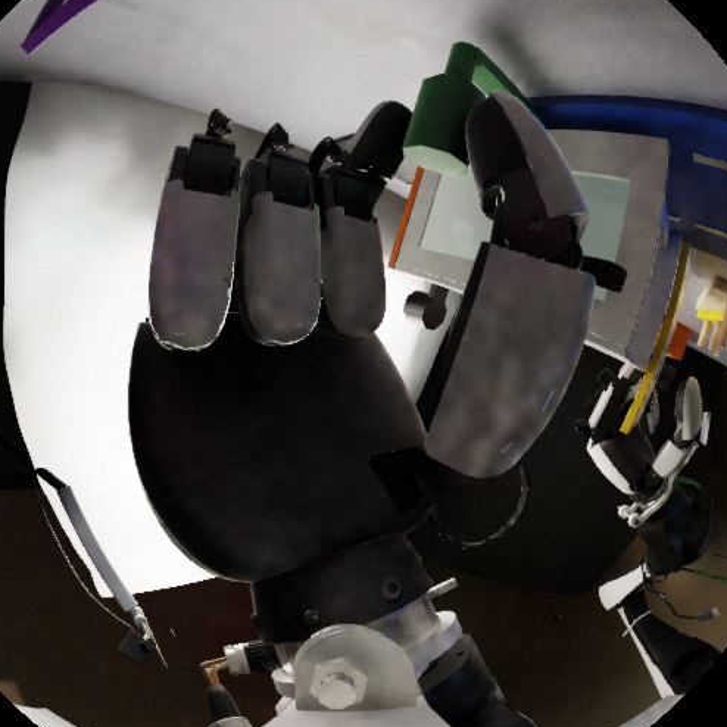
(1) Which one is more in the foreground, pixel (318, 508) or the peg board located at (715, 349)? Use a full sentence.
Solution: In this photo, of pixel (318, 508) and the peg board located at (715, 349), the one closer to the camera is pixel (318, 508).
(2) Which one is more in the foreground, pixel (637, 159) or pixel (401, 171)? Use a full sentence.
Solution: In this photo, of pixel (637, 159) and pixel (401, 171), the one closer to the camera is pixel (637, 159).
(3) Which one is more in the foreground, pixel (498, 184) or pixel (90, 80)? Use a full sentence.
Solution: In this photo, of pixel (498, 184) and pixel (90, 80), the one closer to the camera is pixel (498, 184).
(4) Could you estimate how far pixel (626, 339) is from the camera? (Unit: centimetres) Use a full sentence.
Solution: The range from the camera to pixel (626, 339) is 8.5 cm.
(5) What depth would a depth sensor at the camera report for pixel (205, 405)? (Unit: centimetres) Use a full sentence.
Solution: Pixel (205, 405) appears at a camera distance of 7.1 cm.
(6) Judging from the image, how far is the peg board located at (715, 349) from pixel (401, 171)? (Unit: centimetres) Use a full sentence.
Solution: Taking depth into account, the peg board located at (715, 349) and pixel (401, 171) are 36.8 cm apart.
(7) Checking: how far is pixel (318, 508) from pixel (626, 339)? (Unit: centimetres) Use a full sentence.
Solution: The vector from pixel (318, 508) to pixel (626, 339) has a length of 10.6 cm.
